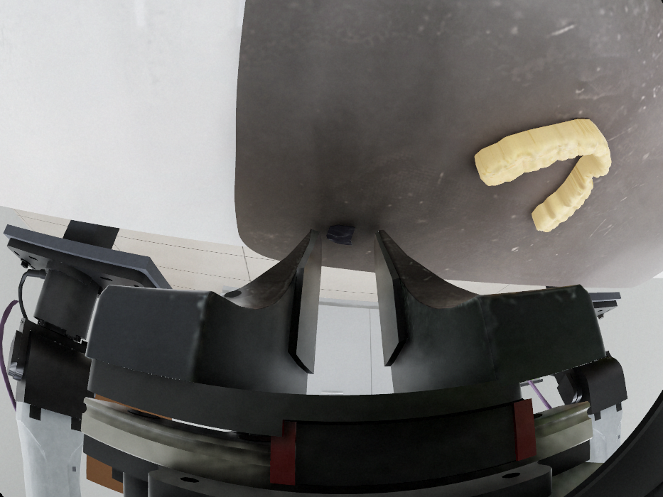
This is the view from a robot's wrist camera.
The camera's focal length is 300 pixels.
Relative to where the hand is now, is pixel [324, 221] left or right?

left

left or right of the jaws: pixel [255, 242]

left

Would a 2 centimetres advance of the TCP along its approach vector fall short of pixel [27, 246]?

No.

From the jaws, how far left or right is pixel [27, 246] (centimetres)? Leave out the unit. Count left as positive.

32.3

